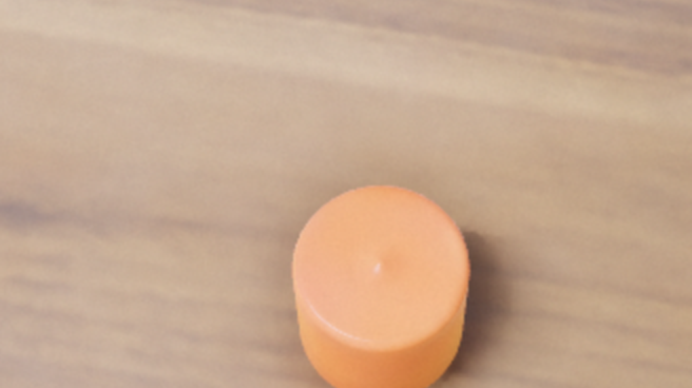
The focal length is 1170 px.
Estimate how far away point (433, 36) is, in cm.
22.6
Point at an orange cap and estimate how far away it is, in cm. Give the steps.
Pixel: (353, 270)
Edge pixels: (295, 293), (465, 293)
Size in the image = 465 - 295 = 170 px
Physical size: about 2.5 cm
Distance = focal length * physical size / size in the image = 1170 * 2.5 / 170 = 17.2 cm
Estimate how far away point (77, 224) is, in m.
0.205
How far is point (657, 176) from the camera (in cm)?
21.0
